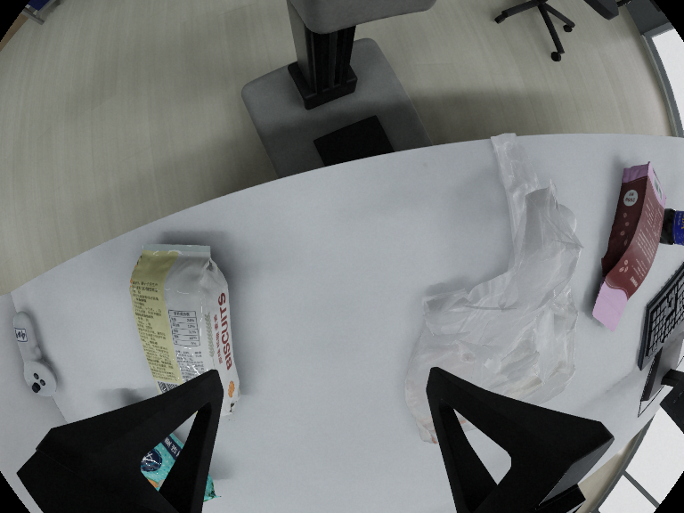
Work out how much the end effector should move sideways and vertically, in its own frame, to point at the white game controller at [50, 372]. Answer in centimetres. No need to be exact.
40 centimetres to the left, 14 centimetres down

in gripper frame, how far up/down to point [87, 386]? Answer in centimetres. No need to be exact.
15 centimetres down

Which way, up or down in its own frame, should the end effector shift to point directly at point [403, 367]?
Down

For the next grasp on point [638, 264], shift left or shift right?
Right

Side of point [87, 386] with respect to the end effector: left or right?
Left

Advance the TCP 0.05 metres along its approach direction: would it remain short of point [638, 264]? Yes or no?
Yes

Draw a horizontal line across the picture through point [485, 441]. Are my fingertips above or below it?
Above

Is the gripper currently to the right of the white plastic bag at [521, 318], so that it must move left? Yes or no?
No

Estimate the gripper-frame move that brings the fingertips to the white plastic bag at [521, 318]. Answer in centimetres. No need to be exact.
16 centimetres to the right, 2 centimetres down, 7 centimetres forward

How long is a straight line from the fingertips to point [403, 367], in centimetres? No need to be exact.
16 centimetres

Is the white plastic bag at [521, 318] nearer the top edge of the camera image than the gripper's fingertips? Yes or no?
Yes

